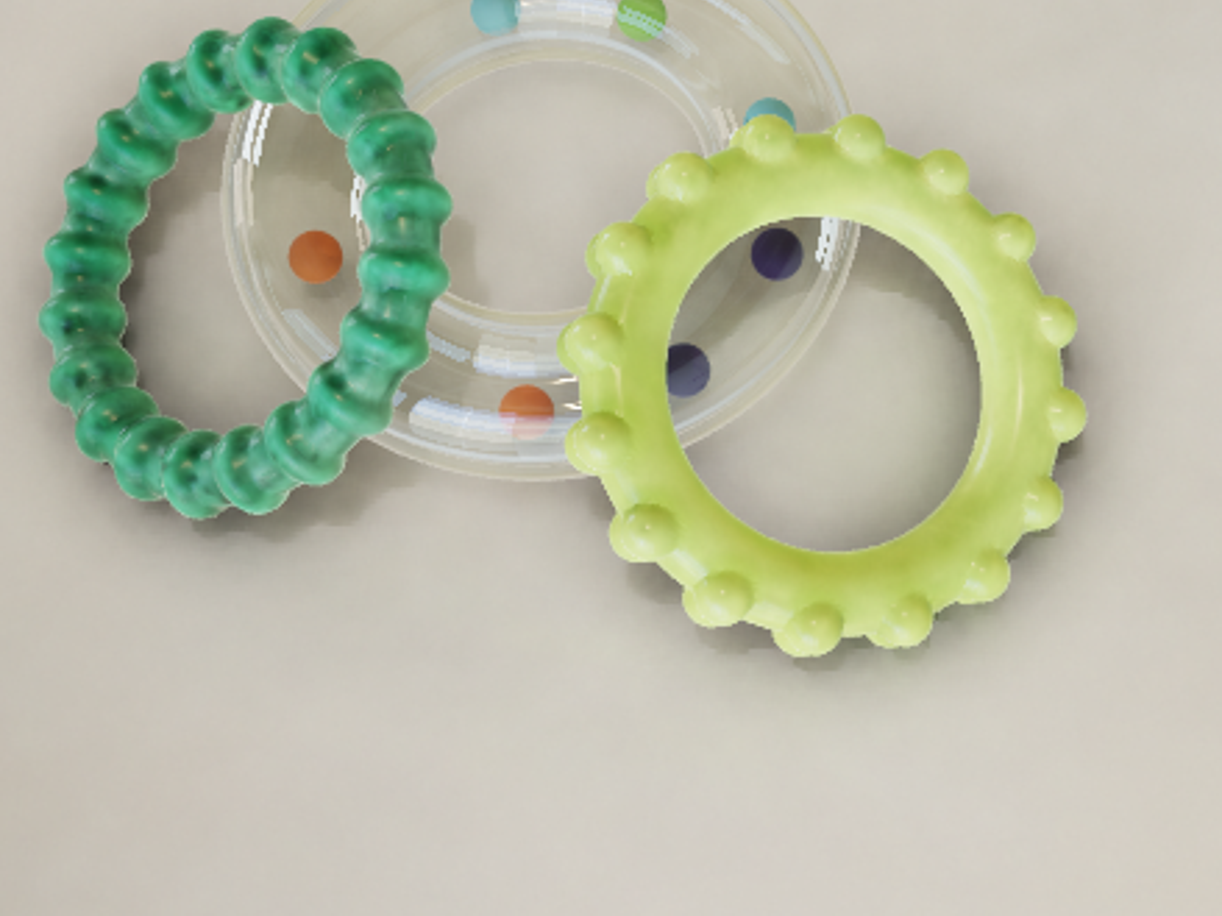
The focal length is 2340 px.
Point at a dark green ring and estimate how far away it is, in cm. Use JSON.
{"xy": [93, 246], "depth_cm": 30.2}
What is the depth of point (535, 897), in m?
0.279
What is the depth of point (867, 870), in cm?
28.2
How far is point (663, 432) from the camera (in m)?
0.277
